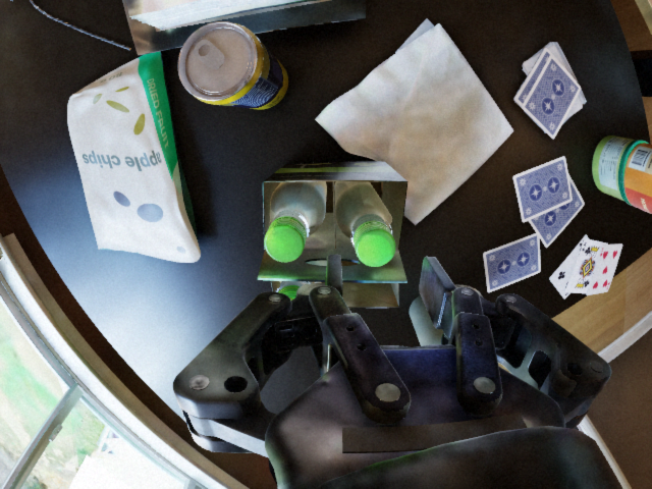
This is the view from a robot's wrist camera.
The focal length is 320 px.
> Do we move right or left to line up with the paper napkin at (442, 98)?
For the paper napkin at (442, 98), it's right.
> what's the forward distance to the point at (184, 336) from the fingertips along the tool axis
Around 191 mm to go.
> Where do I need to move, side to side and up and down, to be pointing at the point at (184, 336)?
Slide 242 mm left and 210 mm down.
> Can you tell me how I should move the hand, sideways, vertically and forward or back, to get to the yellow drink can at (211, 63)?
Should be 103 mm left, 118 mm up and 49 mm forward.
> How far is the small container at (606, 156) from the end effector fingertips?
375 mm, roughly.
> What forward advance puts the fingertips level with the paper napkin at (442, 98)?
Roughly 187 mm.
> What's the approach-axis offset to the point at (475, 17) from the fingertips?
Something like 194 mm.
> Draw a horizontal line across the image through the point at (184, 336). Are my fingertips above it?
Yes.
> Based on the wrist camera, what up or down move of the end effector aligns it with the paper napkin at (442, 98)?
Roughly 108 mm up.
